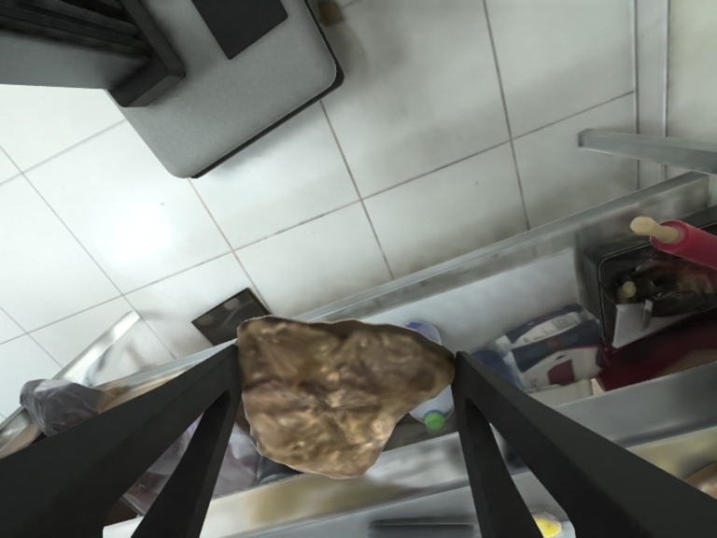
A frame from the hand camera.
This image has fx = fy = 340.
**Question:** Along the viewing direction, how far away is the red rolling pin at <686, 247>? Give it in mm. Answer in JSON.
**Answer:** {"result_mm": 516}

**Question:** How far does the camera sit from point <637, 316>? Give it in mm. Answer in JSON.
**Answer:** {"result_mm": 597}

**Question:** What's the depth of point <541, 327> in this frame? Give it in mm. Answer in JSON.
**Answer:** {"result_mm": 679}

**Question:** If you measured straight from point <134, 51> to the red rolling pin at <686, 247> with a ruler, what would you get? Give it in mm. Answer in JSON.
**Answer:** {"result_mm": 952}

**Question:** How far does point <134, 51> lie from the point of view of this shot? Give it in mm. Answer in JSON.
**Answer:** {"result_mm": 580}

